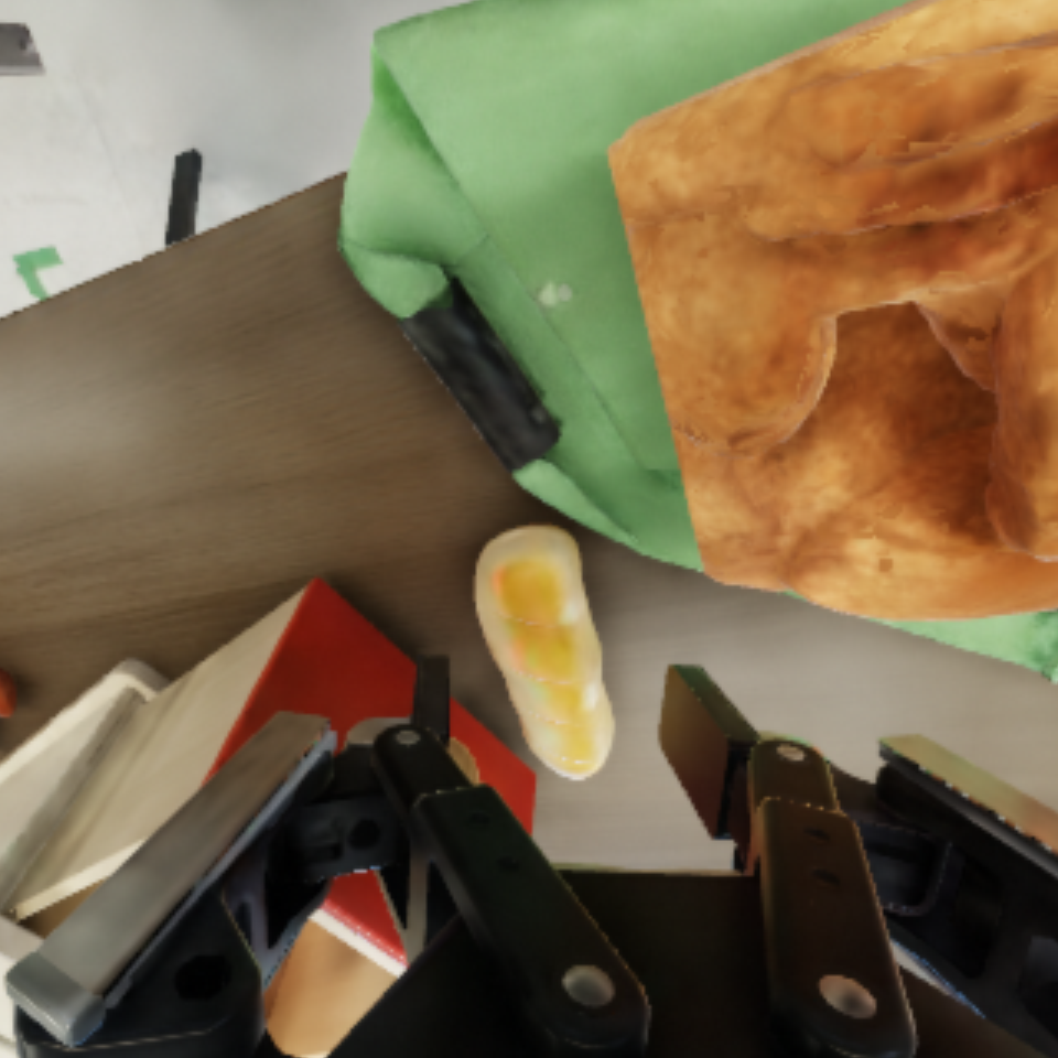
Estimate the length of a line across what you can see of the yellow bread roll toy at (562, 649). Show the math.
Real size ≈ 3.1 cm
Endpoints: (499, 664), (598, 641)
Apparent size = sqrt((598 - 499)^2 + (664 - 641)^2) = 102 px
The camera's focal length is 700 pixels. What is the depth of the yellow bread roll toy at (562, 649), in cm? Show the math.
Depth = focal length * real size / apparent size = 700 * 3.1 / 102 = 21.3 cm
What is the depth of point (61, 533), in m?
0.250
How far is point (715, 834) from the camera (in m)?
0.133
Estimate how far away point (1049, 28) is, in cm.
7.9
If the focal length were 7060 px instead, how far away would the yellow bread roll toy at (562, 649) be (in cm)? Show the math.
Depth = focal length * real size / apparent size = 7060 * 3.1 / 102 = 214.6 cm
